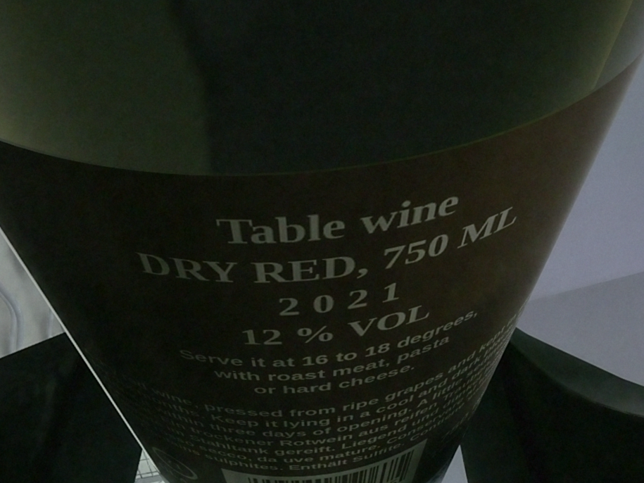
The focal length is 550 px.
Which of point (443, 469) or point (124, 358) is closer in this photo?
point (124, 358)

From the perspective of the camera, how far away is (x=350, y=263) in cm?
4.0

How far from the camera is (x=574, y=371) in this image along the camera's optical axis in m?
0.090

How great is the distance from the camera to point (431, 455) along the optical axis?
8.5 centimetres

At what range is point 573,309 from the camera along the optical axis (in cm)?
64.9

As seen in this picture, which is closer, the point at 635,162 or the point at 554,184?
the point at 554,184

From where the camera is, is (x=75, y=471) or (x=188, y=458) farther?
(x=75, y=471)

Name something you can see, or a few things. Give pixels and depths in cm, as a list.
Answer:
- wire wine rack [11,304]: 31.8 cm

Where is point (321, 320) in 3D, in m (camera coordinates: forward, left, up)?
(0.045, 0.000, -0.006)

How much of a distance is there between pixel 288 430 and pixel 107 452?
0.066 meters

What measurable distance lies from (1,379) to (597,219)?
0.633m

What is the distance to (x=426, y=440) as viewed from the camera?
0.077m

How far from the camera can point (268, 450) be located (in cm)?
6.6

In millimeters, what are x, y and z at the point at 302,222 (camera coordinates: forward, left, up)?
(36, 1, 1)

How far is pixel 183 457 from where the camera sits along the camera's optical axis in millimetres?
76

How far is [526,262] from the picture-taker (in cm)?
5.3

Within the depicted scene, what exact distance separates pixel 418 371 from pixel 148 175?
0.118 ft
